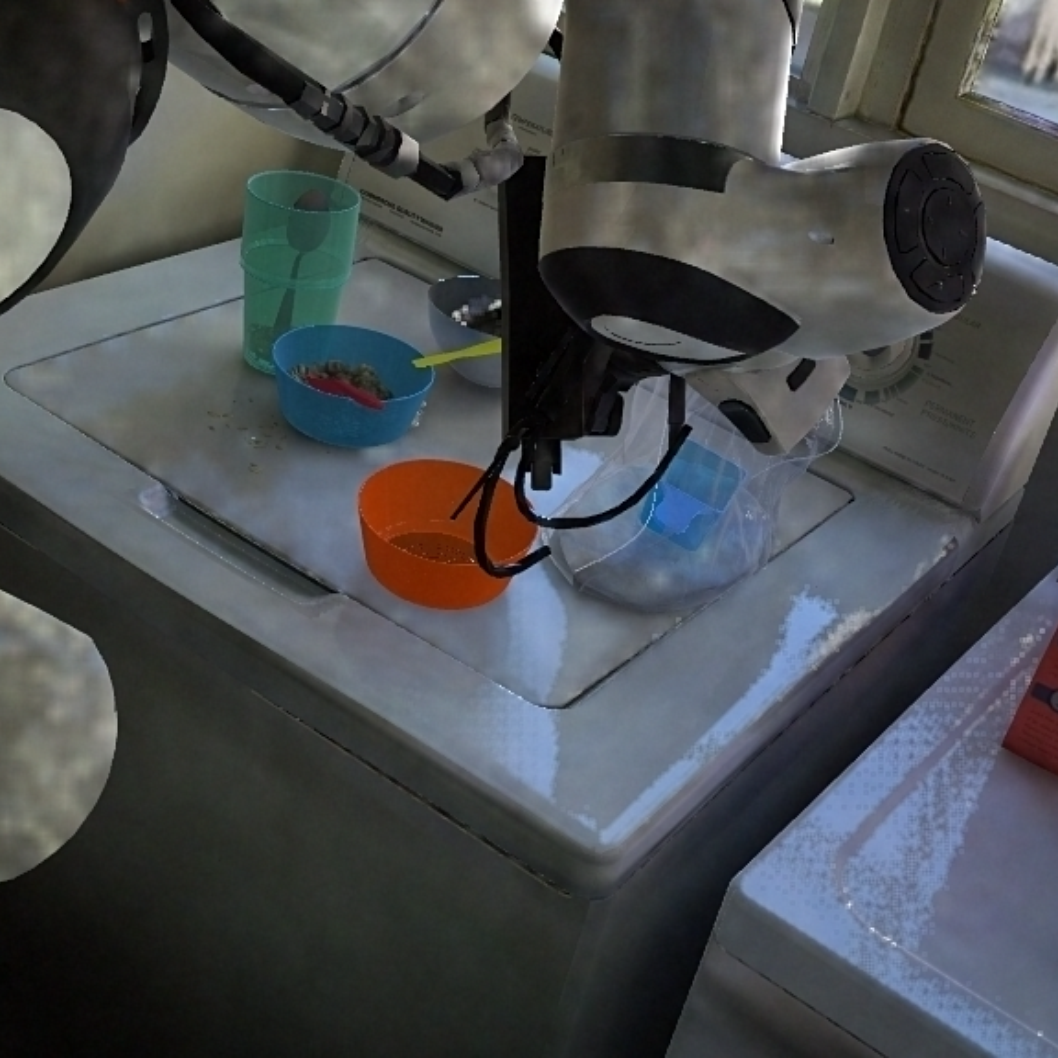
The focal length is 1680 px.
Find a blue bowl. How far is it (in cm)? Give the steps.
Position in the image: (349, 425)
Edges: (277, 386), (429, 386)
Size in pixels = 429 − 277 = 152 px
Real size ≈ 11.5 cm
Depth = focal length × real size ÷ size in pixels = 1680 × 11.5 ÷ 152 = 127.1 cm
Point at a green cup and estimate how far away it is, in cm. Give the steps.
Position in the image: (300, 247)
Edges: (242, 269), (348, 279)
Size in pixels = √((348 − 242)² + (279 − 269)²) = 106 px
Real size ≈ 7.9 cm
Depth = focal length × real size ÷ size in pixels = 1680 × 7.9 ÷ 106 = 125.2 cm
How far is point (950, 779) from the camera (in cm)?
105.5
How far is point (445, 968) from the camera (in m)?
1.031
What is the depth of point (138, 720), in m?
1.120
